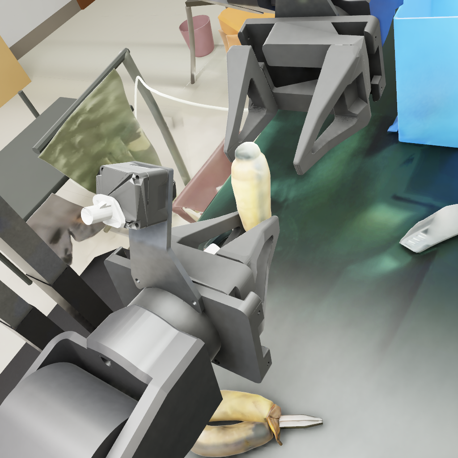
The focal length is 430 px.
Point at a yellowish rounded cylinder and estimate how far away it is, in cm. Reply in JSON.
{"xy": [244, 171], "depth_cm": 27.4}
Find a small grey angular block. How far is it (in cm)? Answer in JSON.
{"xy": [419, 240], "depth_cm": 49.3}
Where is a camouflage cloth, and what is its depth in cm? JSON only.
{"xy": [78, 143], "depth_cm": 107.0}
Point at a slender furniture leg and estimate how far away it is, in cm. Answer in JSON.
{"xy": [189, 16], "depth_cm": 199.5}
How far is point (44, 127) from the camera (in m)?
1.509
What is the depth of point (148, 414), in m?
0.182
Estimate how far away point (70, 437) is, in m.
0.176
